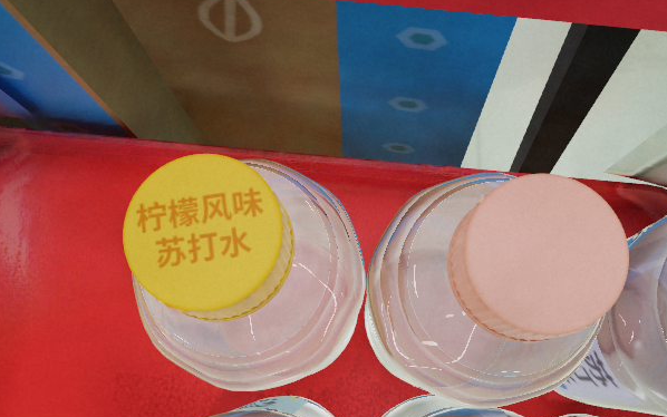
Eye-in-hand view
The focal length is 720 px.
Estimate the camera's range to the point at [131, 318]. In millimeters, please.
327 millimeters
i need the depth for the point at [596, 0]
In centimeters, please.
12.4 centimeters
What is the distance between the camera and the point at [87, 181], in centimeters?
34.1 centimeters
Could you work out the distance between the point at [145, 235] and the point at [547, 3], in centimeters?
8.3 centimeters
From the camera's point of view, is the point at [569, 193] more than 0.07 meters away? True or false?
True
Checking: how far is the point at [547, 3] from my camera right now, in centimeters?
12.7 centimeters
